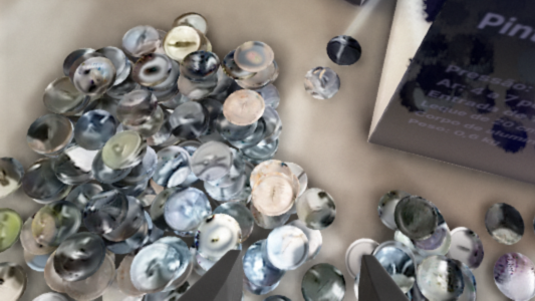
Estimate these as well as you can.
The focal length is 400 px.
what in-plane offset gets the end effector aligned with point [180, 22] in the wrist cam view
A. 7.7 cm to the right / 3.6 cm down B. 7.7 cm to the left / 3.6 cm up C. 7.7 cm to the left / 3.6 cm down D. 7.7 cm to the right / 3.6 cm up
B. 7.7 cm to the left / 3.6 cm up
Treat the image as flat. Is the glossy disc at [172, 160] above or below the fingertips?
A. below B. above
B. above
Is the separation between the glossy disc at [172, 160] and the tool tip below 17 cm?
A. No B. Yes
B. Yes
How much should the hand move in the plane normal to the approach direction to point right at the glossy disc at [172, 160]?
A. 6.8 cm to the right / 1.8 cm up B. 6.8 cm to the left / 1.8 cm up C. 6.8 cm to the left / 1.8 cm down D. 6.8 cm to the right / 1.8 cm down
C. 6.8 cm to the left / 1.8 cm down
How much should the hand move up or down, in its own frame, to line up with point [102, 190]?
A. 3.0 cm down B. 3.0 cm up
A. 3.0 cm down
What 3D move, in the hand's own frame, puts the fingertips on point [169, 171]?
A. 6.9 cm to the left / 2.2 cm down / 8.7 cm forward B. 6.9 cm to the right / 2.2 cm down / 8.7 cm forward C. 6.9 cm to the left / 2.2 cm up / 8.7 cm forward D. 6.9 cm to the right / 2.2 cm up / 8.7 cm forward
A. 6.9 cm to the left / 2.2 cm down / 8.7 cm forward
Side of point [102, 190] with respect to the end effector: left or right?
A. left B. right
A. left
